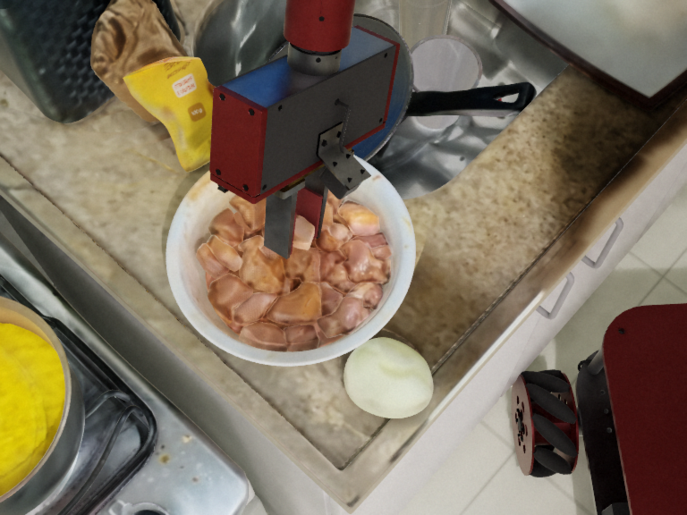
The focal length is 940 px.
How far off is the peeled pale onion @ [405, 392] from whoever took this picture? -> Approximately 75.6 centimeters.
100 centimeters — is the yellow spice packet @ [183, 92] closer than that to the camera? Answer yes or no. -> Yes.
Judging by depth only, is pixel [628, 1] nearer to the viewer than the stove grate @ [60, 326]? Answer yes or no. -> No.
Which of the two, pixel [12, 45] or pixel [432, 161], is further from the camera? -> Pixel [432, 161].
Pixel [500, 379] and pixel [223, 234]: which of them is farther from the lens? -> Pixel [500, 379].
Is pixel [650, 43] more than 50 centimeters from where the picture was taken? Answer yes or no. -> Yes.
Not the pixel distance, the real one: how far is the stove grate @ [60, 326] from the peeled pale onion @ [405, 392]? -> Approximately 31.2 centimeters.
